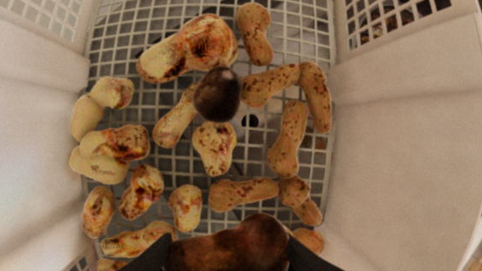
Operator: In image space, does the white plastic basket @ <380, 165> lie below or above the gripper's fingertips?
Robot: above
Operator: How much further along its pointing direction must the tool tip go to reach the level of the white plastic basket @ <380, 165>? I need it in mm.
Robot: 45
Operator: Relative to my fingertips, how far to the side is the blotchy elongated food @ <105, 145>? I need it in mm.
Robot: left: 100
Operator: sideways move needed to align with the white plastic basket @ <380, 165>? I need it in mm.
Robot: right: 126
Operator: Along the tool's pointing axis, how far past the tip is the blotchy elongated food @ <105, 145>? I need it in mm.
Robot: 72
